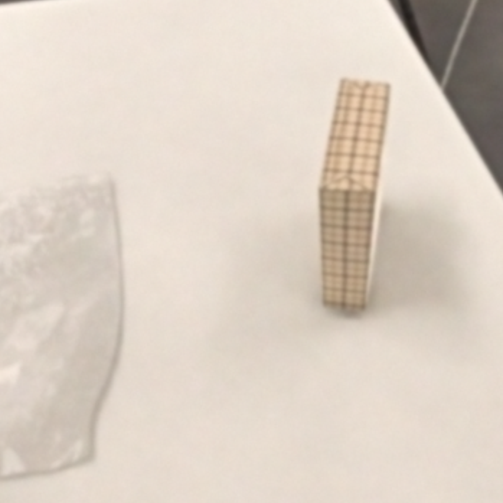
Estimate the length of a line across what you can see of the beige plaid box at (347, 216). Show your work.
Real size: about 14.0 cm
Opposite edges: (337, 308), (362, 80)
Size in the image = sqrt((362 - 337)^2 + (308 - 80)^2) = 229 px
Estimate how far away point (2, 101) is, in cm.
66.6
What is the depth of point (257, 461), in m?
0.44
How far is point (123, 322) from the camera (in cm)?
50.4
